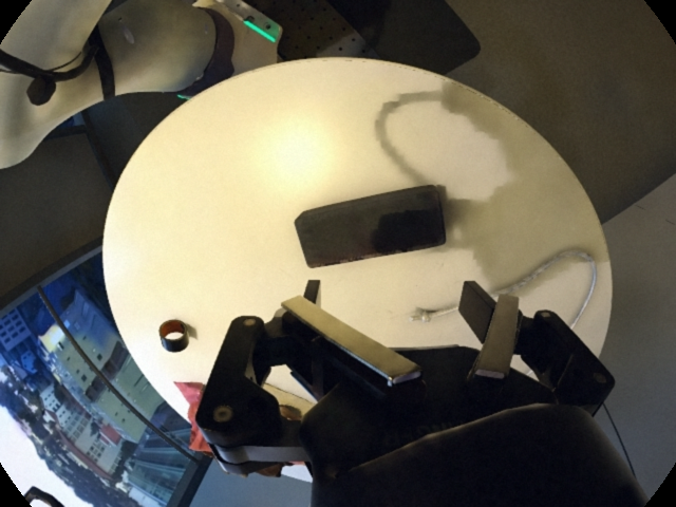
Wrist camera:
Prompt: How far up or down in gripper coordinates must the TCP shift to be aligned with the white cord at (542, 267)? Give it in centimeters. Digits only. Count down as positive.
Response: 1.4

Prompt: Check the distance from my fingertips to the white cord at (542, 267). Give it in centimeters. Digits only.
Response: 19.1

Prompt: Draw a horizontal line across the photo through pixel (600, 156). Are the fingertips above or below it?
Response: below

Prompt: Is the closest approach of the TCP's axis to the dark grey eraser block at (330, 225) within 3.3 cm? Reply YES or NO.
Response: NO

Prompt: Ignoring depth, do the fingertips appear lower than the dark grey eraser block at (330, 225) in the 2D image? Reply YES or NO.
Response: YES

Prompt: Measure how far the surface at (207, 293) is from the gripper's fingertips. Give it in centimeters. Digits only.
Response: 26.1

